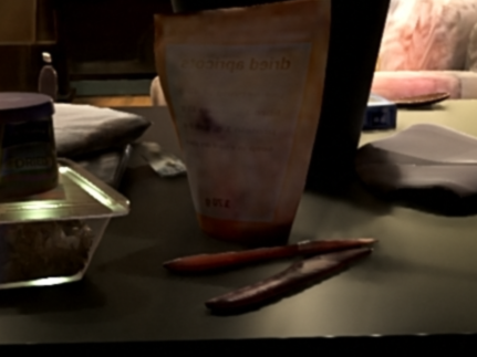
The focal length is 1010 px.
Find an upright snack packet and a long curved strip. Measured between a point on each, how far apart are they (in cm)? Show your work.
Upright snack packet: at (272, 101), depth: about 80.3 cm
Long curved strip: at (290, 277), depth: about 73.0 cm
Difference across the image: about 14.2 cm
Depth difference = 80.3 - 73.0 = 7.3 cm
Total distance = sqrt(difference across the image^2 + depth difference^2) = sqrt(14.2^2 + 7.3^2) = 16.0 cm
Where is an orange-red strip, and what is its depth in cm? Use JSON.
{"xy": [209, 263], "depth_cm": 76.7}
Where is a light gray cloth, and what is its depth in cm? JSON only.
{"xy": [393, 167], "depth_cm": 101.7}
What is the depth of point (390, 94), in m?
2.758
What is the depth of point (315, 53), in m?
0.793
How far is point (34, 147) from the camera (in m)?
0.734
